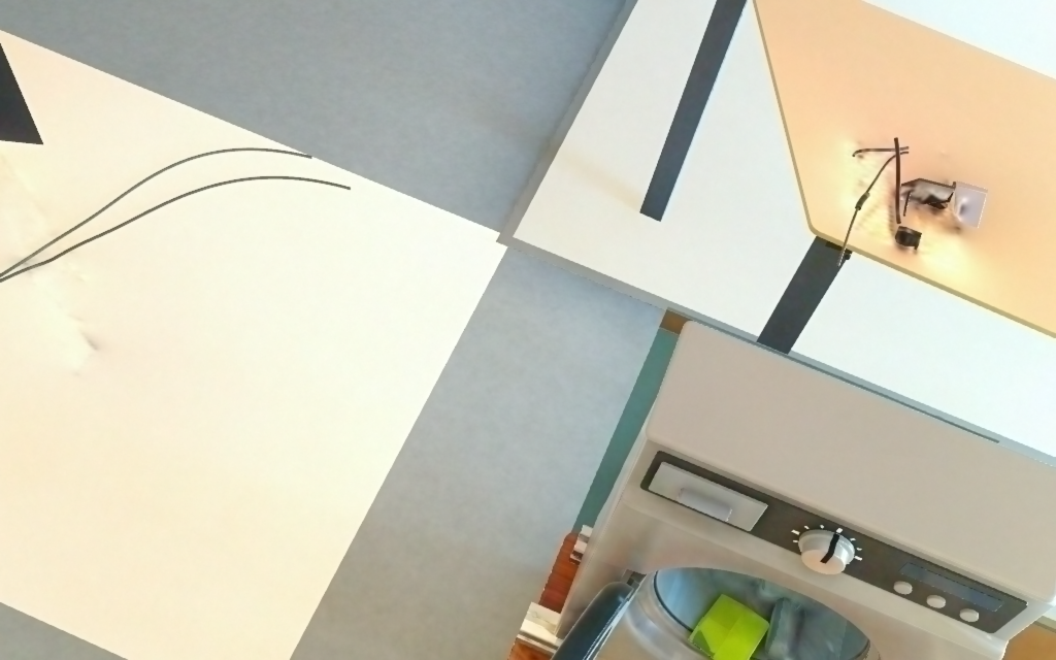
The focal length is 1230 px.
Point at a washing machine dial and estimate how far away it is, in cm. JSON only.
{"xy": [824, 555], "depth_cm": 110.1}
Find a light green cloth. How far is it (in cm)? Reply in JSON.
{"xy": [716, 638], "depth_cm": 138.4}
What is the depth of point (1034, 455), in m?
2.686
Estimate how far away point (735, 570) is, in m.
1.184
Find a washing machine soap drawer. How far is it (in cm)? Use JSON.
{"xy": [716, 495], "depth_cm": 111.7}
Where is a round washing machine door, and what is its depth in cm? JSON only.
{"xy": [571, 648], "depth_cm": 111.6}
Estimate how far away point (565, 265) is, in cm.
277.8
